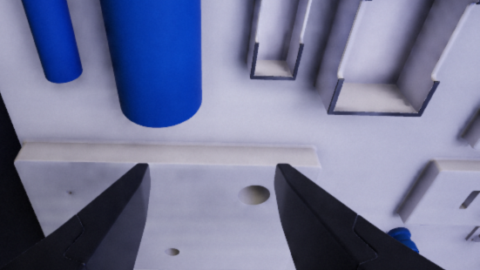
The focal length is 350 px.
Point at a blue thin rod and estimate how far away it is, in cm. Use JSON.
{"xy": [49, 30], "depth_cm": 12.4}
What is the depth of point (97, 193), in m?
0.183
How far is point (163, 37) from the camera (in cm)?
10.6
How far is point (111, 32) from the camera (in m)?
0.111
